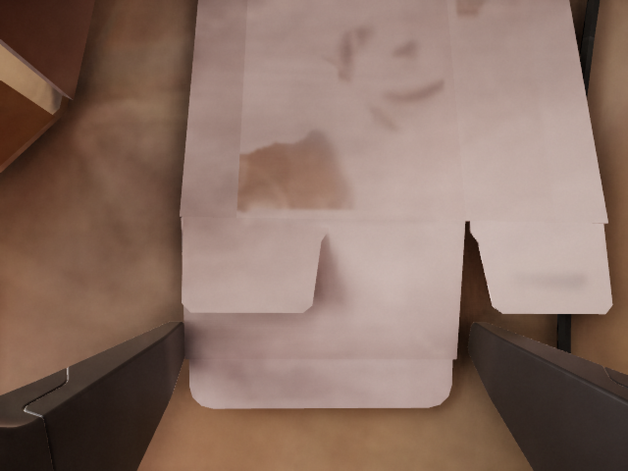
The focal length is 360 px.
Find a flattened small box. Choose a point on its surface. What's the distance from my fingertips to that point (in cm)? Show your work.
Where the fingertips would meet: at (329, 338), depth ≈ 10.9 cm
Flattened small box: at (314, 247), depth ≈ 10.0 cm
Forward = object depth − fingertip depth = 10.0 − 10.9 = -0.9 cm
Right of the fingertips ≈ -0.5 cm
Down from the fingertips ≈ -2.8 cm
Straight-line distance = √(forward² + right² + down²) = √((-0.9)² + (-0.5)² + (-2.8)²) = 3.0 cm
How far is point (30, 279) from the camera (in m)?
0.111
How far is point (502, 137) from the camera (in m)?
0.109
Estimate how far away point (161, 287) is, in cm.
11.1
